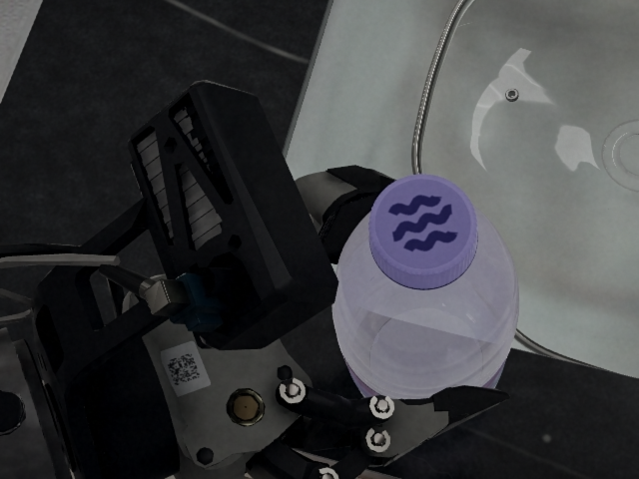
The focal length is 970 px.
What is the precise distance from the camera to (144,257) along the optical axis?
21.78 inches

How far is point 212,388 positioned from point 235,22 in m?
0.329

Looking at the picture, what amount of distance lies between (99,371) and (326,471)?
0.084 meters

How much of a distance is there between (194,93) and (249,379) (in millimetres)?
114

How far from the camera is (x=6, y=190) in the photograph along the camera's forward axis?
57.8 cm

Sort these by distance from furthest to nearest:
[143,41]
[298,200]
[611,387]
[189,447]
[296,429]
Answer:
[143,41], [611,387], [296,429], [189,447], [298,200]

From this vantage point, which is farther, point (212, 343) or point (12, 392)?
point (12, 392)

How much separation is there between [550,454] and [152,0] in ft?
1.188

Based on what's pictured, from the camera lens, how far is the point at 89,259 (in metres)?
0.246

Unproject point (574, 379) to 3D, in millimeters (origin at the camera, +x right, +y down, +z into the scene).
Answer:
(133, 73, 503)

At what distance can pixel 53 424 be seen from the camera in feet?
0.970

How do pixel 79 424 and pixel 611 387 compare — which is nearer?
pixel 79 424

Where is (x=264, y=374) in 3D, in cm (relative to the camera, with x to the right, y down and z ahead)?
(-1.9, 4.6, 33.1)

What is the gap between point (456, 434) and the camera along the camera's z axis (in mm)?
501

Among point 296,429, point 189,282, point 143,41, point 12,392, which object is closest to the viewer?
point 189,282

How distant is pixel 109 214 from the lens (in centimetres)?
56.5

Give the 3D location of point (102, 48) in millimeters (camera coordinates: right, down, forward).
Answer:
(-135, -119, 602)

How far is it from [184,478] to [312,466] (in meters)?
0.043

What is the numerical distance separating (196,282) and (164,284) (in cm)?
1.0

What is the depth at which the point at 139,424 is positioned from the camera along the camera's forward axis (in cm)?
30.8

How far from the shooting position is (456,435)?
0.501 m

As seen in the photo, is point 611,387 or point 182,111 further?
point 611,387

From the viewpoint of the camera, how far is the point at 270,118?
0.572 m
